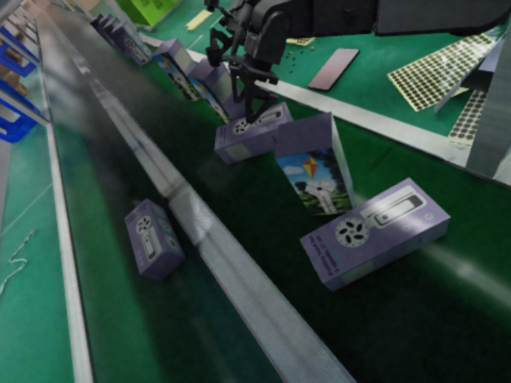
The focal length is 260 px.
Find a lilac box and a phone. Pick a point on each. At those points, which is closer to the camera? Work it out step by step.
Lilac box: at (368, 238), depth ≈ 37.5 cm
Phone: at (331, 72), depth ≈ 65.9 cm
Comparison: 37.5 < 65.9
Answer: lilac box
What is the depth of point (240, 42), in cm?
59.0
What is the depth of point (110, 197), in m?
0.89
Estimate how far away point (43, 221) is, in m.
1.01
